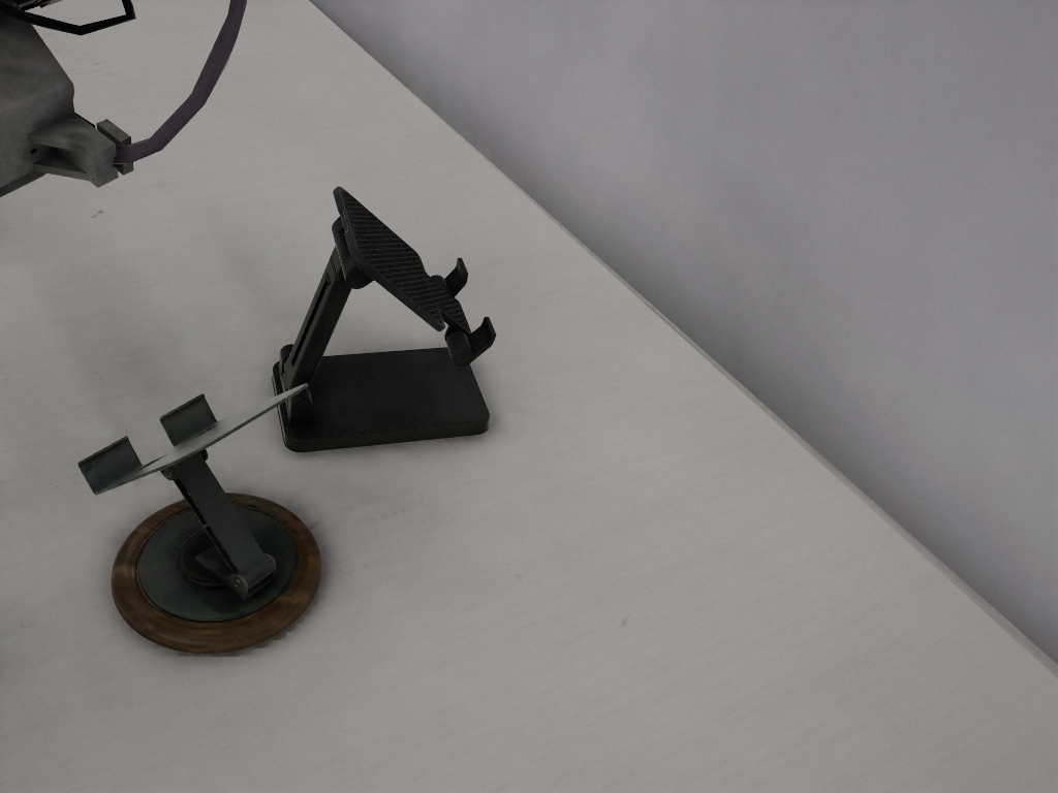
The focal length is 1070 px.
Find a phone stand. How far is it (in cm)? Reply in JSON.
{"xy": [193, 577], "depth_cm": 48.8}
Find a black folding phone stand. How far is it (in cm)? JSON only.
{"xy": [356, 411], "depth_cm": 59.4}
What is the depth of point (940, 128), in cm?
54.6
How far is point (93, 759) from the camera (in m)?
0.430
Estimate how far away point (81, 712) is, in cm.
44.4
